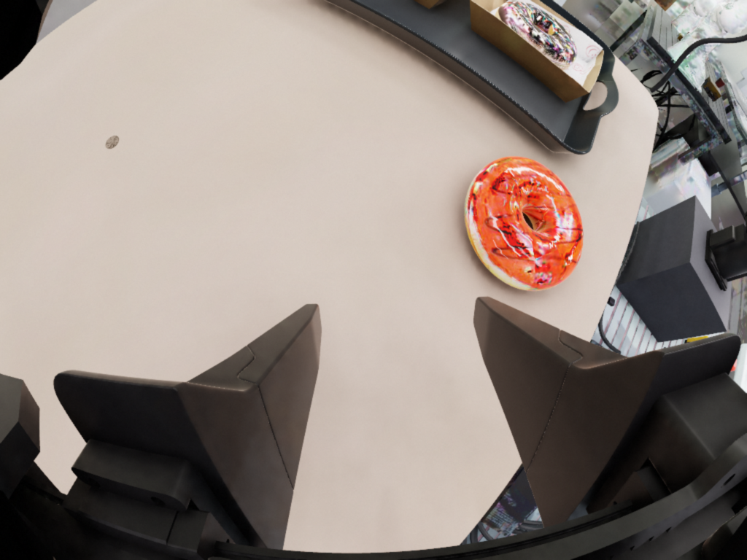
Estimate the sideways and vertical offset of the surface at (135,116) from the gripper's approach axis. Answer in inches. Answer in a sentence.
The in-plane displacement from the gripper axis to the surface at (135,116) amounts to 6.9 in left and 3.4 in up.

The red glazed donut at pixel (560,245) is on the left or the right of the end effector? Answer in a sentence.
For alignment with the red glazed donut at pixel (560,245), the direction of travel is right.

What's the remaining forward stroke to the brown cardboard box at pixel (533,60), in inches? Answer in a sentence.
Depth-wise, along the approach, the brown cardboard box at pixel (533,60) lies in front of the fingers by 8.7 in.

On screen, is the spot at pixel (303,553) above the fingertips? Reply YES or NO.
NO.

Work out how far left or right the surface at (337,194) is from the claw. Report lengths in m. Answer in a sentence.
The lateral offset of the surface at (337,194) from the gripper fingertips is 0.028 m left.

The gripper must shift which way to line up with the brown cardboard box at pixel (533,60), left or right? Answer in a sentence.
With the gripper as reference, the brown cardboard box at pixel (533,60) sits to the right.

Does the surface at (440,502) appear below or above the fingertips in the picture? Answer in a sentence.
In the picture, the surface at (440,502) is below the fingertips.

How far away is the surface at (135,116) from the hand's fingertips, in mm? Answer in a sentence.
Distance from the claw tips to the surface at (135,116) is estimated at 233 mm.

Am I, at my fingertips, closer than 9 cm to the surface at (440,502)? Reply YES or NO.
NO.

